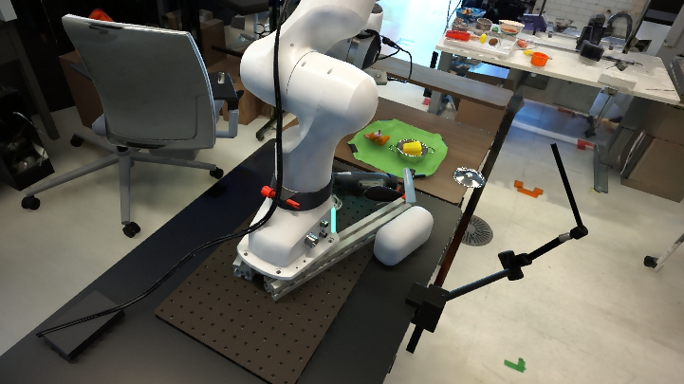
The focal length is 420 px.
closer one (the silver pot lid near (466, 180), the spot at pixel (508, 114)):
the silver pot lid near (466, 180)
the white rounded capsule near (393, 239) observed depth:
34.8 in
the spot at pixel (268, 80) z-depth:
26.6 in
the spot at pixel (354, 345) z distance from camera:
31.1 in
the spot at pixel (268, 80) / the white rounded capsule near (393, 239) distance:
16.4 in
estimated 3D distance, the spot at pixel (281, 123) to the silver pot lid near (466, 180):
29.2 in
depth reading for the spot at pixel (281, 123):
27.7 in
